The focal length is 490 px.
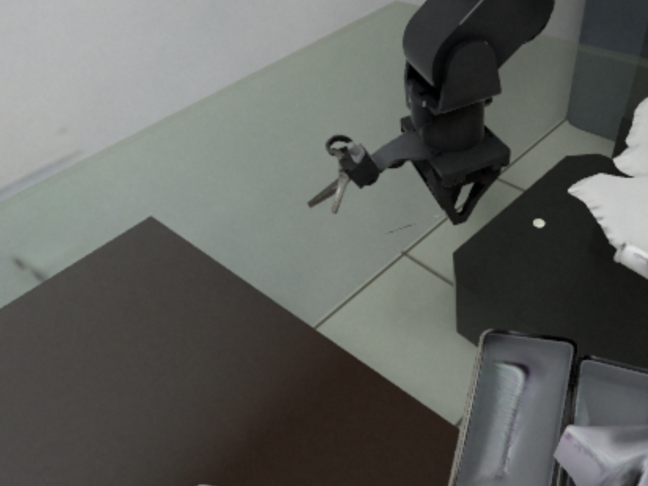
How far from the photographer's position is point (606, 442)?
28.6cm

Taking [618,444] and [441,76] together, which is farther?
[441,76]

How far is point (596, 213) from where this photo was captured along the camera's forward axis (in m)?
0.464

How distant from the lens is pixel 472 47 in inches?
13.54

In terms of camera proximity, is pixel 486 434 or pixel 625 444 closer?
pixel 625 444

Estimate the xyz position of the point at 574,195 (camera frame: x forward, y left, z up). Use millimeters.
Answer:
(489, -264, 50)

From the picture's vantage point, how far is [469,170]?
402 mm

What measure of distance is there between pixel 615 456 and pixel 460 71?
0.906ft

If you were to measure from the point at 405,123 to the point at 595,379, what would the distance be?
0.275 meters

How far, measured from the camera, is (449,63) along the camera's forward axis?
0.349m

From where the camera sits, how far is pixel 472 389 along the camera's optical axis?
344mm

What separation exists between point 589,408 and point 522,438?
5.9 centimetres

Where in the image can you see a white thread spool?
[634,261]

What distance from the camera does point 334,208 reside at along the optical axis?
1.809ft

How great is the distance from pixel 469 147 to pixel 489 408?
0.704 ft

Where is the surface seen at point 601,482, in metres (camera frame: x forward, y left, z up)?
(0.274, -0.163, -0.140)

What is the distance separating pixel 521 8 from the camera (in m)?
0.342

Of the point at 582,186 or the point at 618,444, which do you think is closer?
the point at 618,444

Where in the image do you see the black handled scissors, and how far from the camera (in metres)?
(342, 184), 0.573 metres
